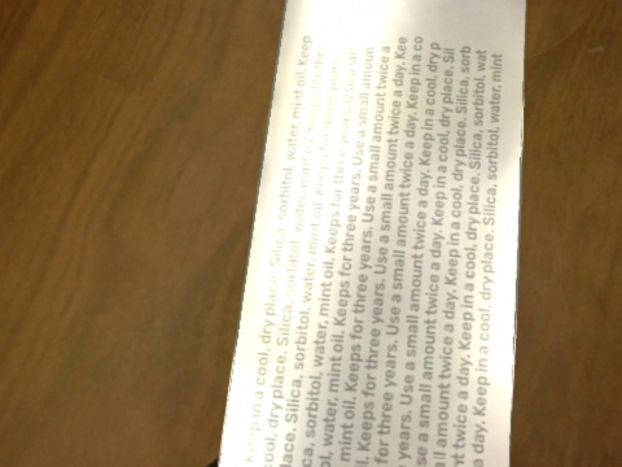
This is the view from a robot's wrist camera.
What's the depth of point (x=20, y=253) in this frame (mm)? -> 336 millimeters
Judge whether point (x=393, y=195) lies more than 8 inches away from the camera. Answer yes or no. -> No
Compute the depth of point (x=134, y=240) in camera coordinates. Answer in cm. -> 34 centimeters
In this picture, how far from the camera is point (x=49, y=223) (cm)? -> 34 centimeters
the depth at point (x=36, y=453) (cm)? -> 31 centimeters
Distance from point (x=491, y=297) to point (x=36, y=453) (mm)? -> 226 millimeters
